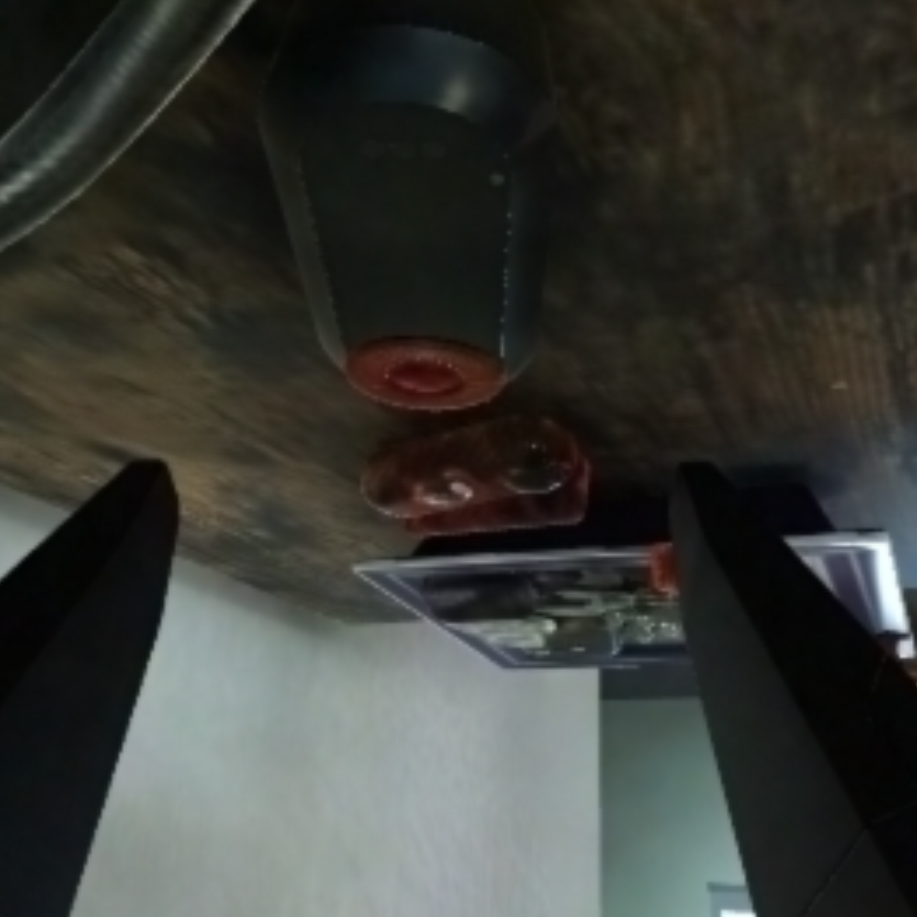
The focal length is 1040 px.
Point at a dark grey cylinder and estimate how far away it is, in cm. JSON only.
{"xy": [393, 47], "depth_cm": 11.8}
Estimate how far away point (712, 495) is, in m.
0.118
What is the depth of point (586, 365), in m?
0.231
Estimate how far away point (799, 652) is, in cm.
9.5
